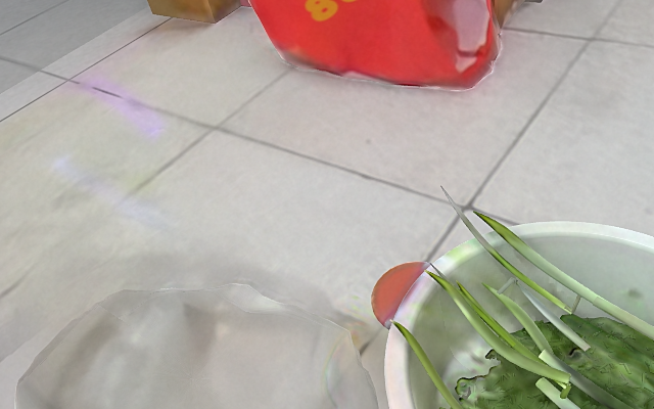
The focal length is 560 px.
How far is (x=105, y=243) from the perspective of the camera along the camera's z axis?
2.231 ft

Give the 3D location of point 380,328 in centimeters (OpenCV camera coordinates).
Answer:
(5.0, 11.6, 51.9)

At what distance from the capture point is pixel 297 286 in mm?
575

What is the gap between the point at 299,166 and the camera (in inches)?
28.54

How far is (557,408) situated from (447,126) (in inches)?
16.33

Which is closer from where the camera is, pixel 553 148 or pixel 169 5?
pixel 553 148

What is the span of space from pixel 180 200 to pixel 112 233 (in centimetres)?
9.1

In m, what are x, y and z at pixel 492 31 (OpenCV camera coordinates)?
(0.242, -0.254, 0.815)

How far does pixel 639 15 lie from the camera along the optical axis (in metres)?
0.850

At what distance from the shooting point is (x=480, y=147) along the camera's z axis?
687 mm

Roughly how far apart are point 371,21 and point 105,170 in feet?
1.419

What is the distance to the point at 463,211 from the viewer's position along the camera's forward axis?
61.2 cm

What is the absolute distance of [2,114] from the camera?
994 millimetres

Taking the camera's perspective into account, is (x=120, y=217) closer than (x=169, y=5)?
Yes

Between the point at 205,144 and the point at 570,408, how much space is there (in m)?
0.594

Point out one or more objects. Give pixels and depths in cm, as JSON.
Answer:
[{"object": "green onion", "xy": [498, 228], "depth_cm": 44.2}]

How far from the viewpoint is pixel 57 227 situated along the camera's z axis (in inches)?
28.39

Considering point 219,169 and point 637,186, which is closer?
point 637,186
